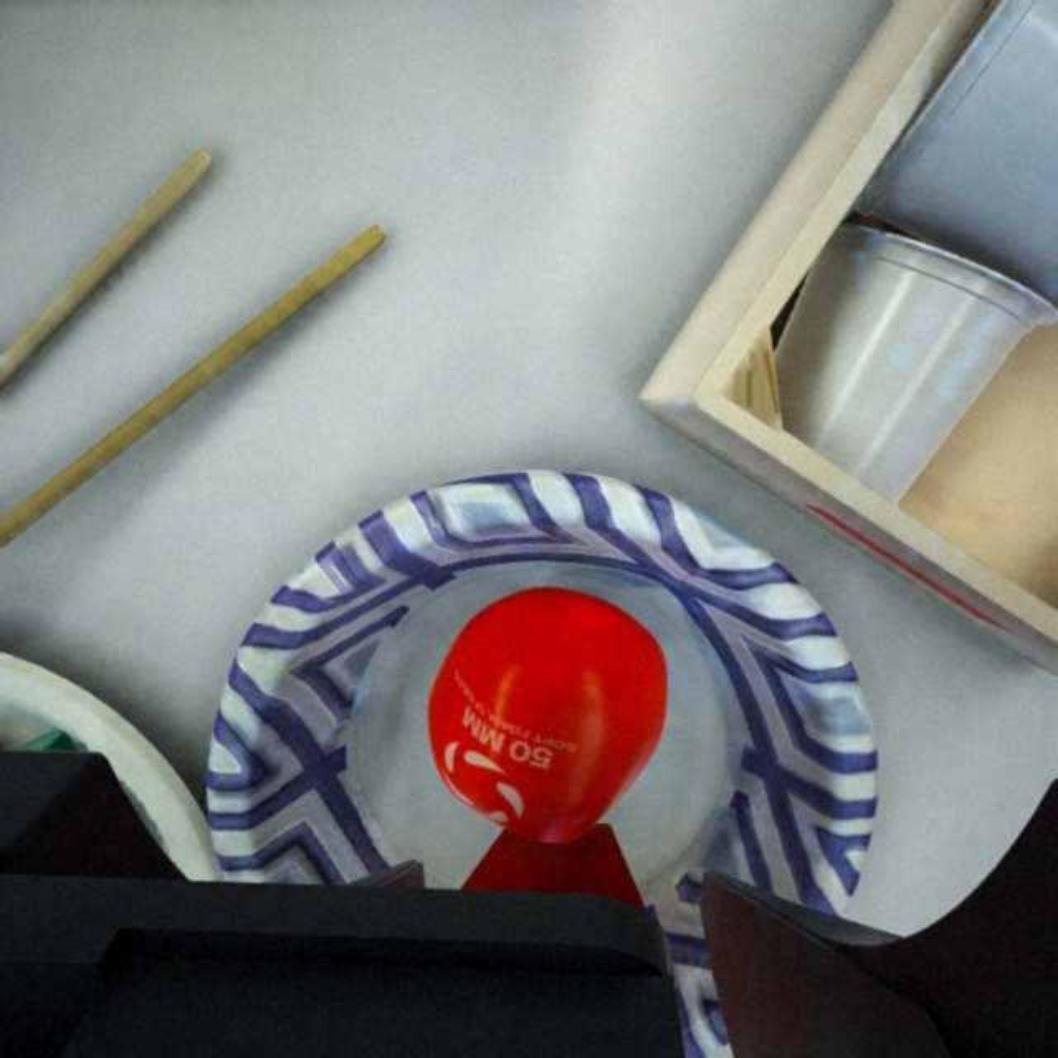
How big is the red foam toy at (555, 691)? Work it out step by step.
Physical size ≈ 5.4 cm
Edge pixels: (487, 818), (606, 600)
Apparent size = √((606 − 487)² + (818 − 600)²) = 248 px
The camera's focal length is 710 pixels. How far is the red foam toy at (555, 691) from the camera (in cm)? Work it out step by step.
Distance from the camera = focal length × physical size / apparent size = 710 × 5.4 / 248 = 15.5 cm
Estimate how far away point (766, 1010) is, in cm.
10.6
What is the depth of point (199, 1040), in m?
0.03
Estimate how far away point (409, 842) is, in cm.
19.5
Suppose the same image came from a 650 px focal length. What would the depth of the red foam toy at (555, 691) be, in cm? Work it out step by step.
Distance from the camera = focal length × physical size / apparent size = 650 × 5.4 / 248 = 14.2 cm
